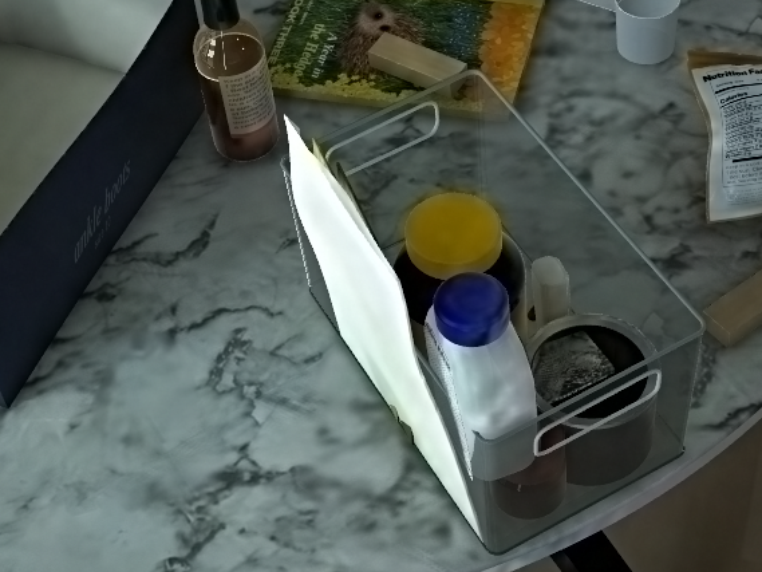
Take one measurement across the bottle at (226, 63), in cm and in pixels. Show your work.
Physical size ≈ 4.8 cm
Edges: (197, 70), (265, 54)
Size in the image = √((265 - 197)² + (70 - 54)²) = 70 px
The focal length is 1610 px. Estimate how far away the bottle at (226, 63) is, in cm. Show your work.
Depth = focal length · physical size / size in the image = 1610 · 4.8 / 70 = 110.4 cm
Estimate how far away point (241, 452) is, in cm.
101.1
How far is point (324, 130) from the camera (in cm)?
118.2
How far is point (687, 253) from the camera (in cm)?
108.1
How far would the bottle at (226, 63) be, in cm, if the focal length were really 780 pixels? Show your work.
Depth = focal length · physical size / size in the image = 780 · 4.8 / 70 = 53.5 cm
